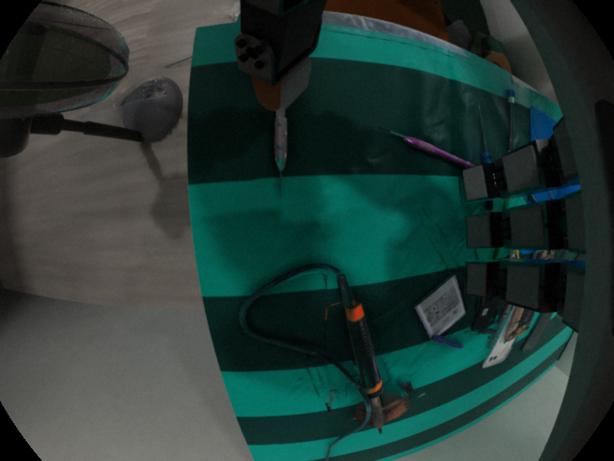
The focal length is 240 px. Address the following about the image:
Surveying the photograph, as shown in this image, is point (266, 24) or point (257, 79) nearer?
point (266, 24)

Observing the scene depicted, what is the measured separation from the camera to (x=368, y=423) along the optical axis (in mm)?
226

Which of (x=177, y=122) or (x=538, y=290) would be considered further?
(x=177, y=122)

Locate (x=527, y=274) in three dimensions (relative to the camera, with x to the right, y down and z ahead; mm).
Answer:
(141, 28, 108)

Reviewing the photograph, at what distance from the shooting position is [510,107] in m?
0.170

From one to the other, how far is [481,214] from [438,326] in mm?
132

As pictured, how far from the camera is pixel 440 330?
225mm

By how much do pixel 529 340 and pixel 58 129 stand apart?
110.7 centimetres

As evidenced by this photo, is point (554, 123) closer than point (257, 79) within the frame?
No

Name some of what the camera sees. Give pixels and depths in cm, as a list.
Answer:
- opened phone [516, 325]: 25.4 cm
- soldering iron cord [337, 271]: 18.7 cm
- screwdriver [281, 125]: 15.0 cm

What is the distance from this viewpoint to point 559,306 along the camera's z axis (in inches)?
3.20

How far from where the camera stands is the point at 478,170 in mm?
155

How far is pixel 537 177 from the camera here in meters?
0.099

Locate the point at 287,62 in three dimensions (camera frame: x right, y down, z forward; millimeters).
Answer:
(-8, -73, 87)

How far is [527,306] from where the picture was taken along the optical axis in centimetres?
10.4

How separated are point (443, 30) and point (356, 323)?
927mm

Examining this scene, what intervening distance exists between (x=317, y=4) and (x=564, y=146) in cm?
13.2

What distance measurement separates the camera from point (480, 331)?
24.2 centimetres
